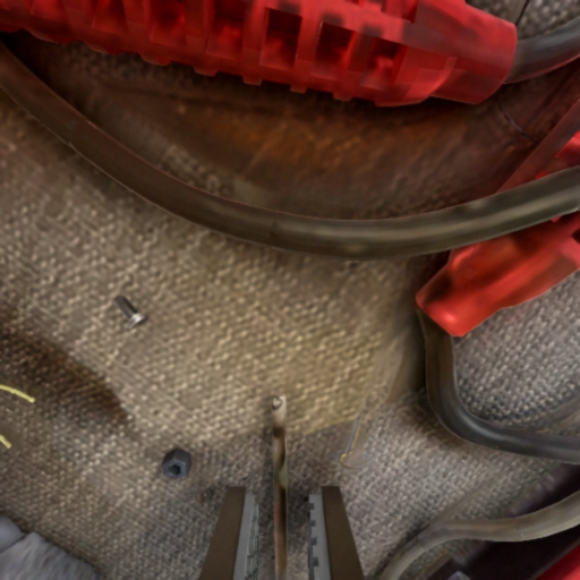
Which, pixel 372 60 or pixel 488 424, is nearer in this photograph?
pixel 372 60

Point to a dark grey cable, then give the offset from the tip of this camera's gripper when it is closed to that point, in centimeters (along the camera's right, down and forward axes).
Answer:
[428, 238], offset (2.1, -6.9, -3.8)

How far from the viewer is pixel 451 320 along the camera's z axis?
64mm

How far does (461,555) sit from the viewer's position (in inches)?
3.77

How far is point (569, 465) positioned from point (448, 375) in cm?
4.9

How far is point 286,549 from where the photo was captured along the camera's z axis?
3.58 inches

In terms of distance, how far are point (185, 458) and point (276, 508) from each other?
2.8 cm

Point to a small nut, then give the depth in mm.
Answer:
(180, 462), 84 mm

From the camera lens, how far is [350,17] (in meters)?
0.046

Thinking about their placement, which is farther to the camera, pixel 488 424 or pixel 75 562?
pixel 75 562

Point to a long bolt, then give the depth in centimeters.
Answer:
[278,395], 7.9 centimeters

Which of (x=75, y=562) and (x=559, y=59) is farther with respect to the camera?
(x=75, y=562)

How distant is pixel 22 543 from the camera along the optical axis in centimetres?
9.1

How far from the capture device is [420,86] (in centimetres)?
5.3

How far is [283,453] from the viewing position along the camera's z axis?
0.272 ft

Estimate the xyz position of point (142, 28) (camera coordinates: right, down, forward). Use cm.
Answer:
(-2.1, -3.6, 4.6)

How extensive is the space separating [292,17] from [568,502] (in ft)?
0.321

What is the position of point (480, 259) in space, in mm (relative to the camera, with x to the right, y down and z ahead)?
(34, -5, 59)

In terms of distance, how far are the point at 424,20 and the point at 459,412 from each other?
0.243ft

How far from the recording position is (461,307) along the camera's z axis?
0.206ft
